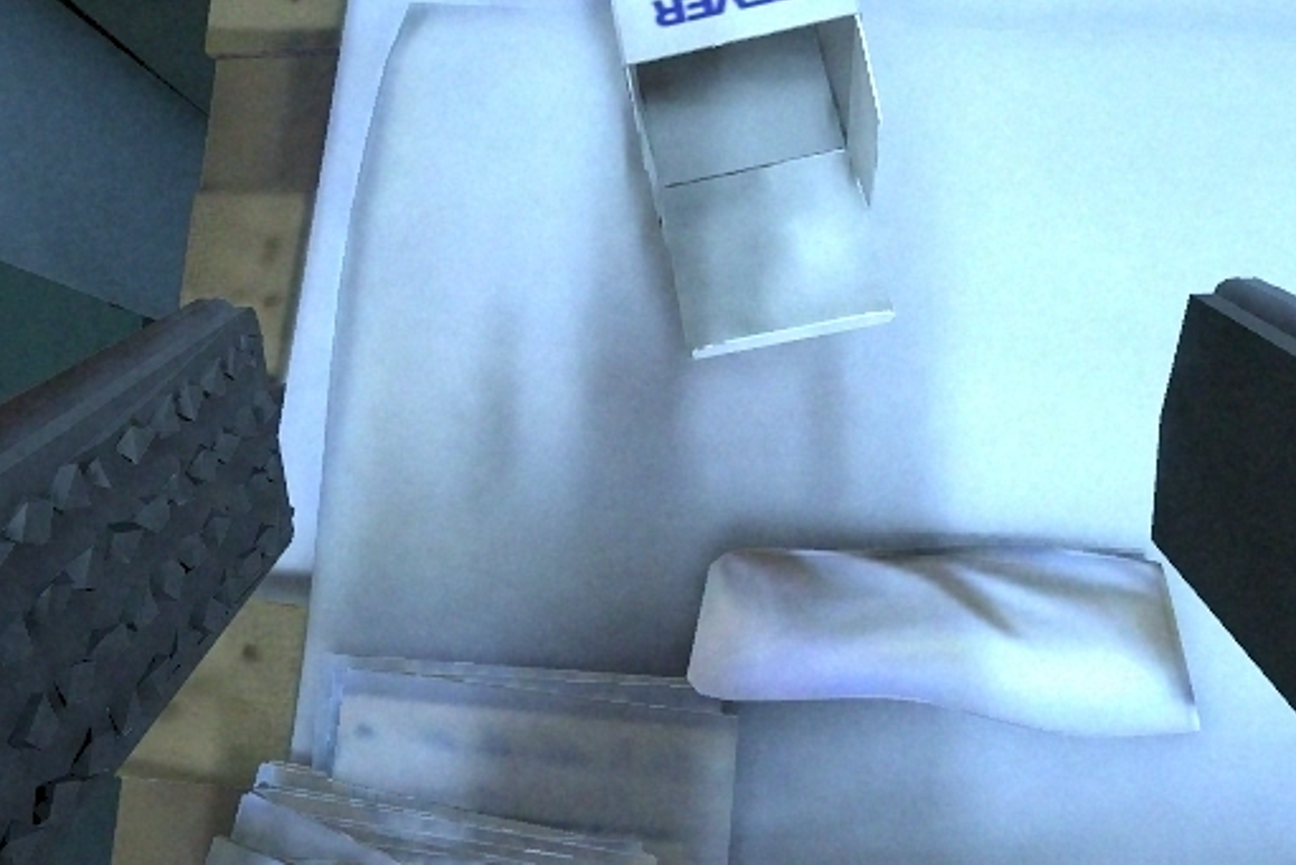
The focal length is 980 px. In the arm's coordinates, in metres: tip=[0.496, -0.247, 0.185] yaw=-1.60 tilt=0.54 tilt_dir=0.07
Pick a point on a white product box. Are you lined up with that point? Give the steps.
White product box: at (782, 252)
Where the gripper would land: (753, 516)
Offset right in the image ≈ 0.011 m
Offset up in the image ≈ 0.051 m
Image right, in the arm's axes = (cos(yaw), sin(yaw)) = (cos(-1.60), sin(-1.60)) = (-0.029, -1.000)
Image up, in the arm's axes = (-sin(yaw), cos(yaw)) = (1.000, -0.029)
Move = offset right * image right + offset up * image up = 0.011 * (-0.029, -1.000) + 0.051 * (1.000, -0.029) = (0.051, -0.012) m
Goal = tip + move = (0.496, -0.247) + (0.051, -0.012) = (0.547, -0.259) m
Length of the move = sqrt(0.051^2 + (-0.012)^2) = 0.052 m
Lined up (within 0.02 m)? 0.052 >= 0.02, so no
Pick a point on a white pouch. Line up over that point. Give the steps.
White pouch: at (764, 630)
Where the gripper would land: (753, 516)
Offset right in the image ≈ 0.003 m
Offset up in the image ≈ -0.036 m
Image right, in the arm's axes = (cos(yaw), sin(yaw)) = (cos(-1.60), sin(-1.60)) = (-0.029, -1.000)
Image up, in the arm's axes = (-sin(yaw), cos(yaw)) = (1.000, -0.029)
Move = offset right * image right + offset up * image up = 0.003 * (-0.029, -1.000) + (-0.036) * (1.000, -0.029) = (-0.036, -0.002) m
Goal = tip + move = (0.496, -0.247) + (-0.036, -0.002) = (0.460, -0.249) m
Length of the move = sqrt((-0.036)^2 + (-0.002)^2) = 0.036 m
Lined up to begin with (within 0.02 m)? 0.036 >= 0.02, so no
